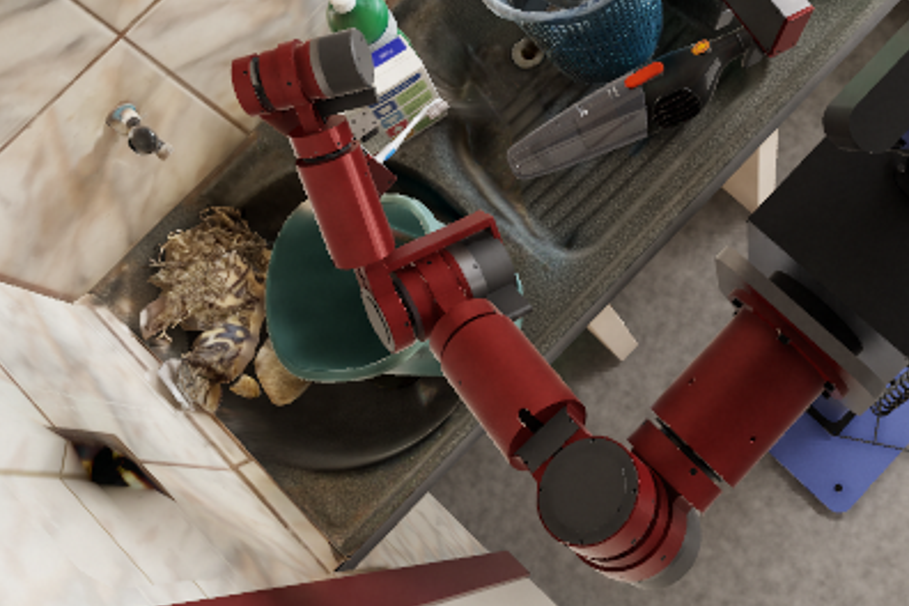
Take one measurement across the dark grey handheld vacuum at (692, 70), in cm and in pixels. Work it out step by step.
True size ≈ 8.4 cm
Edges: (682, 48), (707, 103)
Size in pixels = sqrt((707 - 682)^2 + (103 - 48)^2) = 60 px
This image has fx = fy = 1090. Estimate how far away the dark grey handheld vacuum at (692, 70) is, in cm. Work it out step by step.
Distance from the camera = focal length * true size / size in pixels = 1090 * 8.4 / 60 = 152.6 cm
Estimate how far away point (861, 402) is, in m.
1.00
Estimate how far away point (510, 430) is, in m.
0.97
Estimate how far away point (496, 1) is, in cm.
145.3
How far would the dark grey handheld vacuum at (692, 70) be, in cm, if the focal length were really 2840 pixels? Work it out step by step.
Distance from the camera = focal length * true size / size in pixels = 2840 * 8.4 / 60 = 397.6 cm
